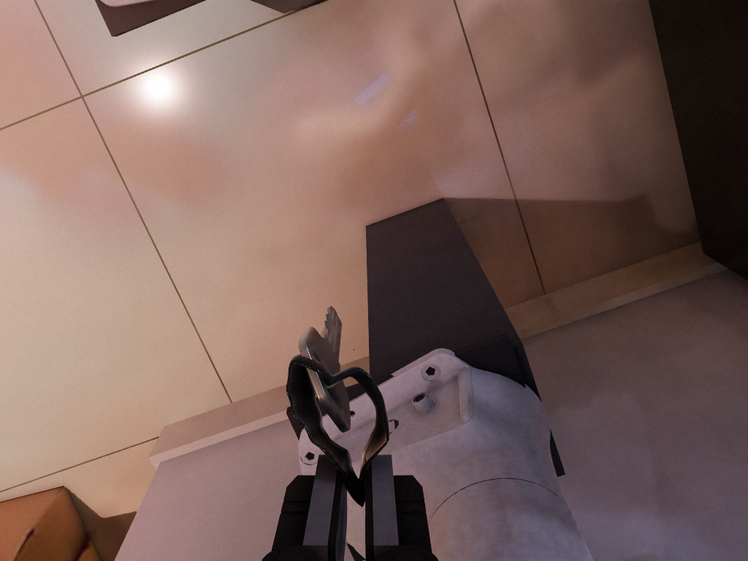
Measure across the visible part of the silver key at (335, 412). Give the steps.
Actual span ≈ 2.0 cm
Edges: (305, 429), (378, 388)
Apparent span = sqrt((378 - 305)^2 + (429 - 388)^2) = 84 px
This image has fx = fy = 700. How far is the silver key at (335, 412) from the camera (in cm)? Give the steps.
Distance from the camera = focal length * actual span / apparent span = 700 * 2.0 / 84 = 16.7 cm
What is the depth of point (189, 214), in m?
1.187
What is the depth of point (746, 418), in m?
0.787
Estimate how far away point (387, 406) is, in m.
0.607
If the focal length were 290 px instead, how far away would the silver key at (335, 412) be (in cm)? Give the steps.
Distance from the camera = focal length * actual span / apparent span = 290 * 2.0 / 84 = 6.9 cm
